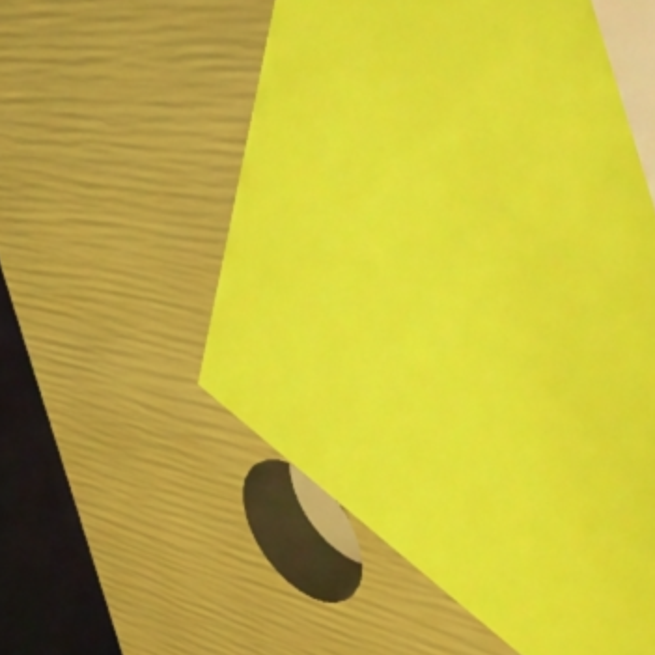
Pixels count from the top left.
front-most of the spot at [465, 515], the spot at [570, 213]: the spot at [570, 213]
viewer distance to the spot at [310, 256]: 32.3 cm
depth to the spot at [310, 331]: 33.4 cm
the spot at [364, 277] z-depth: 31.4 cm
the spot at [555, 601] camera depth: 31.8 cm
